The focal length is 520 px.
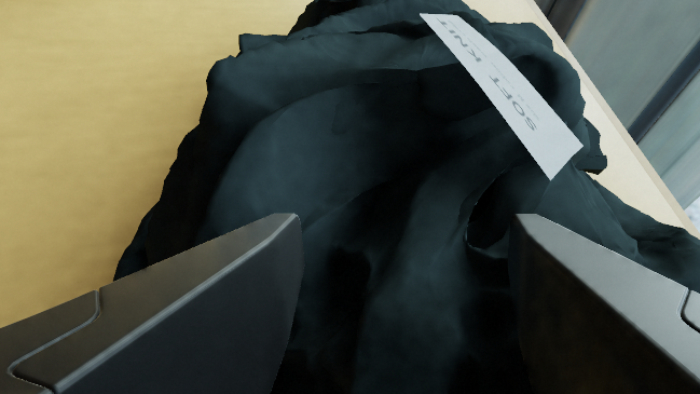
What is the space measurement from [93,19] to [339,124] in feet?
0.722

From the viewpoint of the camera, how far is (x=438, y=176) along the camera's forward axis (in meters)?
0.116

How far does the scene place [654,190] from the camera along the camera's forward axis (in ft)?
0.897

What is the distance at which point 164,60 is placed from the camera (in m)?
0.273

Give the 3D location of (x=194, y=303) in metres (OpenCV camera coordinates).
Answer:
(-0.015, 0.011, 0.055)

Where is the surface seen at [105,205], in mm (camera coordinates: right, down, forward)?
(-94, 4, 218)

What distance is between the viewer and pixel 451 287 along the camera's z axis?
98 millimetres

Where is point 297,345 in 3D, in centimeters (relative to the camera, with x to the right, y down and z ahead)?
(-1.0, 3.0, 10.6)

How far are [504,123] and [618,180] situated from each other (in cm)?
18.7

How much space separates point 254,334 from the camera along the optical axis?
0.068 m

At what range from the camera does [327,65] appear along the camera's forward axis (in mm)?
126

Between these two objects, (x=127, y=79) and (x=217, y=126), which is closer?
(x=217, y=126)

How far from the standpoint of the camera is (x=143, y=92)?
0.847ft

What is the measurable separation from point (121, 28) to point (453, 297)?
25.1 centimetres

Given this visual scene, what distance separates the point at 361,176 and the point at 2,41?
222 millimetres

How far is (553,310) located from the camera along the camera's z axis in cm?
5.9

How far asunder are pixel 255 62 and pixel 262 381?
0.247ft

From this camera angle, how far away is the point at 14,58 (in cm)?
25.8

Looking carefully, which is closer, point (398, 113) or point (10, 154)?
point (398, 113)

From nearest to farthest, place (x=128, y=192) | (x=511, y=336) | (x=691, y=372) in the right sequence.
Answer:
(x=691, y=372)
(x=511, y=336)
(x=128, y=192)

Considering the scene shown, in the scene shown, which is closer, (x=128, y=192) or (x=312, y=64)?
(x=312, y=64)

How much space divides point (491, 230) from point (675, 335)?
69 mm

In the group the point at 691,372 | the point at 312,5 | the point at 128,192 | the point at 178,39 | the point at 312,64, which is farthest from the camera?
the point at 178,39
